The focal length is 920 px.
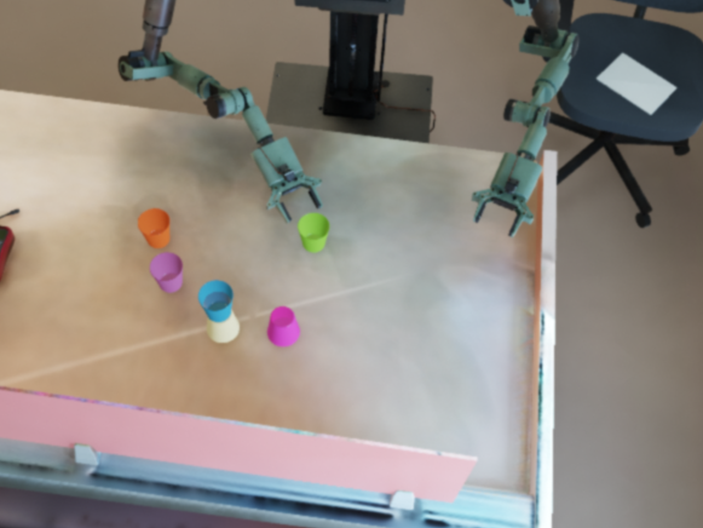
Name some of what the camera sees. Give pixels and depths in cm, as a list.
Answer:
- green plastic cup [311,237]: 233.5 cm
- magenta plastic cup [280,336]: 215.1 cm
- purple plastic cup [165,265]: 224.6 cm
- pale yellow plastic cup [225,333]: 215.9 cm
- blue plastic cup [217,296]: 210.9 cm
- orange plastic cup [160,223]: 231.2 cm

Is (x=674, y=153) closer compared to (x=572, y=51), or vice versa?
(x=572, y=51)

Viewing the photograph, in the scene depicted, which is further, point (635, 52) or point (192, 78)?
point (635, 52)

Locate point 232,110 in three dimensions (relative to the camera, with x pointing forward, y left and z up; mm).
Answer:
(2268, 292, 376)

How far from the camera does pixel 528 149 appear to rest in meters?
2.238

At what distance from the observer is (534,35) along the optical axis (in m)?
2.485

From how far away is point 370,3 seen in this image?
88.89 inches

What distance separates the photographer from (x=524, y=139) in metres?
2.258

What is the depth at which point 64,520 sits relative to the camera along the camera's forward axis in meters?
1.976

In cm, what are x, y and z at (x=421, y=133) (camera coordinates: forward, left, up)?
(296.5, -22.5, 41.7)

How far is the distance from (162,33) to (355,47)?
2.139 ft

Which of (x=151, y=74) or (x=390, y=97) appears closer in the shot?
(x=151, y=74)

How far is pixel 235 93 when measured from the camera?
2.258 metres

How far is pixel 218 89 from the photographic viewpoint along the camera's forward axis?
7.535 ft

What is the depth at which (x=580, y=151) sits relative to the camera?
3.275 m

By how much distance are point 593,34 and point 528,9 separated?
1.005 metres

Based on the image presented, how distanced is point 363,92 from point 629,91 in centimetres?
84.5

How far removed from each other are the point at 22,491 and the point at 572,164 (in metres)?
2.117
